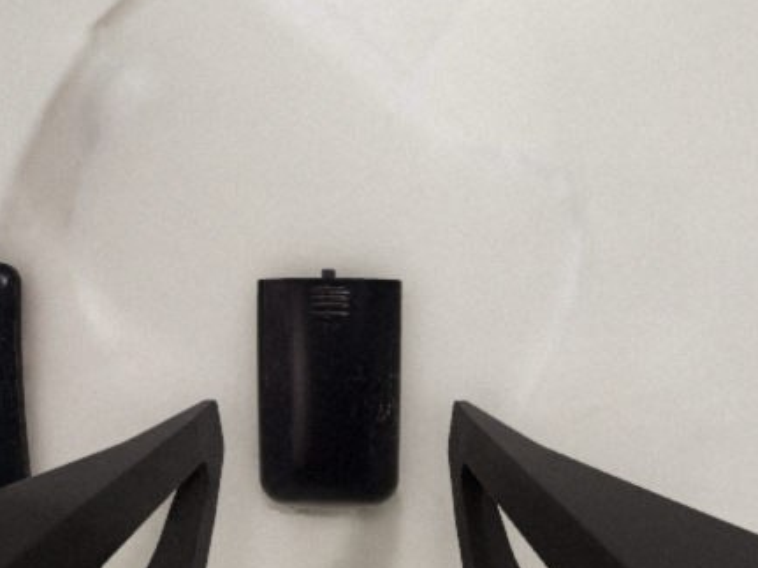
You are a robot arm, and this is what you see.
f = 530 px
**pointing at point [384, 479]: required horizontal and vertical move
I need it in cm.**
1cm to the right / 2cm down

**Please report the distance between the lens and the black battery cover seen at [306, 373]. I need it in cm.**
13cm

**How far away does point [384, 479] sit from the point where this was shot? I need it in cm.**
13cm

